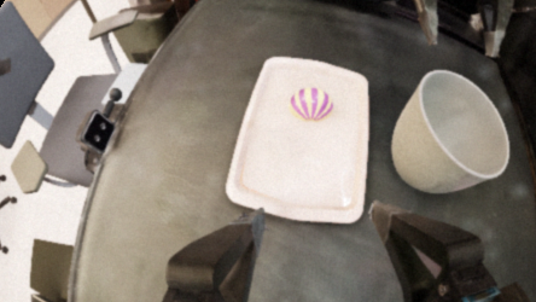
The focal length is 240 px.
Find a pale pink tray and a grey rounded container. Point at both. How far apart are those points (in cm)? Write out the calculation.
Pale pink tray: pixel (286, 183), depth: about 26.1 cm
Grey rounded container: pixel (458, 152), depth: about 26.6 cm
Offset across the image: about 22.6 cm
Depth offset = 26.6 - 26.1 = 0.5 cm
Straight-line distance = sqrt(offset across the image^2 + depth offset^2) = sqrt(22.6^2 + 0.5^2) = 22.6 cm
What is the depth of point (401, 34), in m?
0.386
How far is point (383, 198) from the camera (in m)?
0.270
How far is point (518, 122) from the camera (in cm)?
36.2
